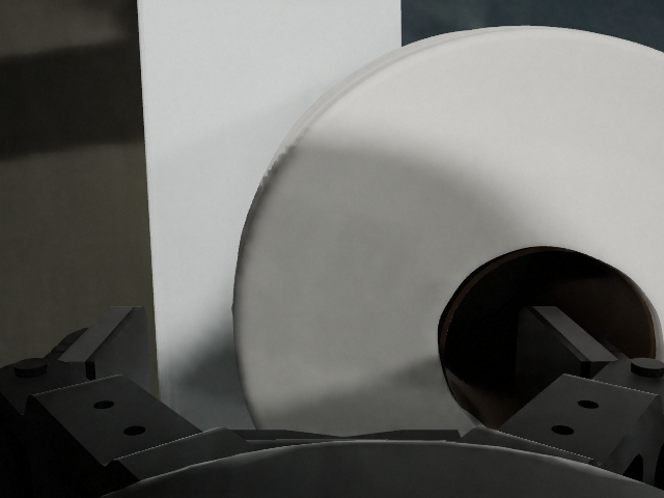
how far the surface at (x=371, y=343) from the surface at (x=358, y=239)
Report lengths in cm.
Answer:
2.2 centimeters
The surface at (x=557, y=402) is how far from the camera?
A) 4.6 centimeters B) 2.4 centimeters C) 9.1 centimeters
Answer:
C
For the surface at (x=33, y=170) and the surface at (x=371, y=343), whose distance to the camera is larger?
A) the surface at (x=33, y=170) B) the surface at (x=371, y=343)
Answer:
A
Camera distance of the surface at (x=358, y=239)?
A) 26.7 centimeters B) 14.6 centimeters C) 48.6 centimeters D) 88.7 centimeters
Answer:
B
Depth reading at the surface at (x=513, y=165)?
A) 6.7 centimeters B) 14.4 centimeters
Answer:
B
